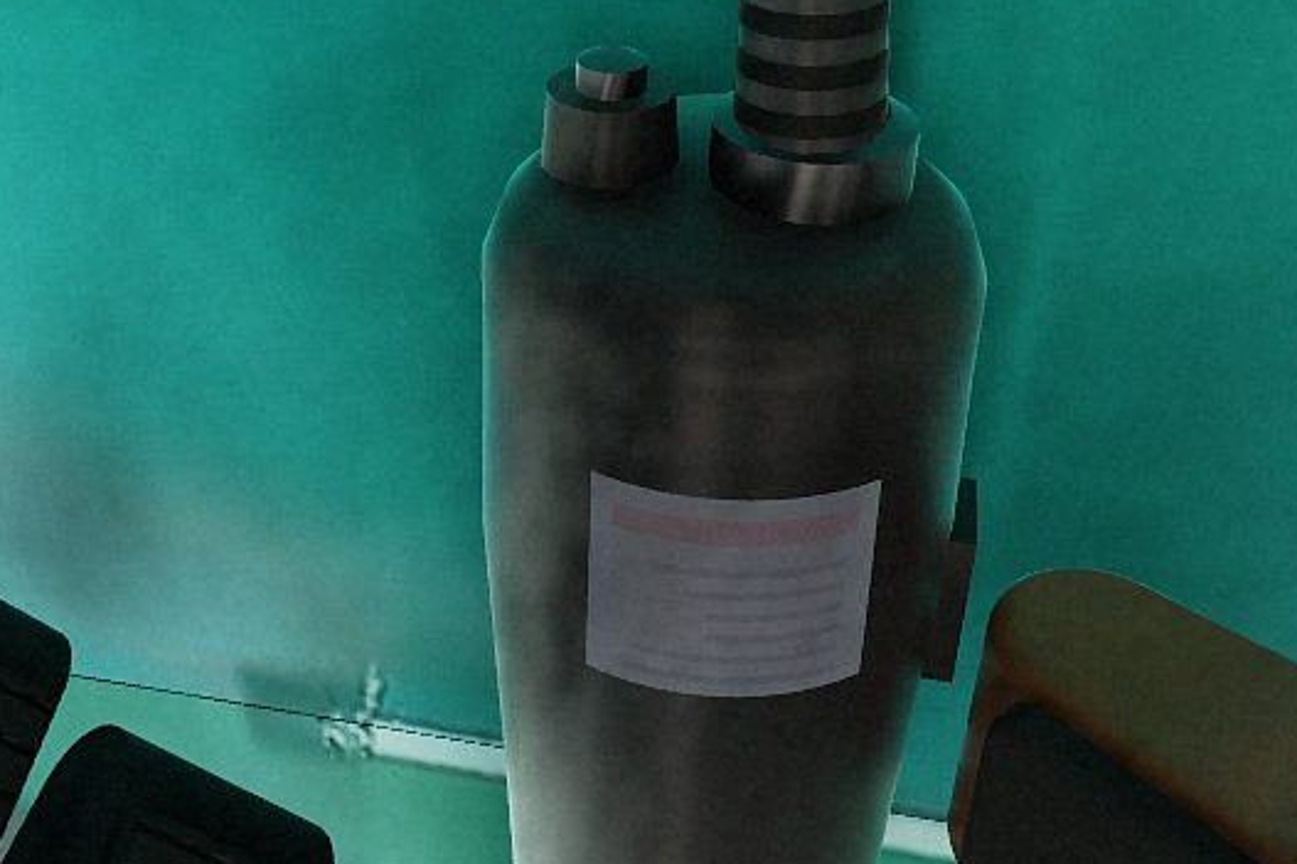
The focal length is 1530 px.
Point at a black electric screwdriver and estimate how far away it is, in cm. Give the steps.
Pixel: (641, 545)
Edge pixels: (482, 460), (962, 460)
Apparent size = 962 - 482 = 480 px
Real size ≈ 3.4 cm
Depth = focal length * real size / apparent size = 1530 * 3.4 / 480 = 10.8 cm
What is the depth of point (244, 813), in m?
0.129
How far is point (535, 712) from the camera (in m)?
0.118
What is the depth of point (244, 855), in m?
0.125
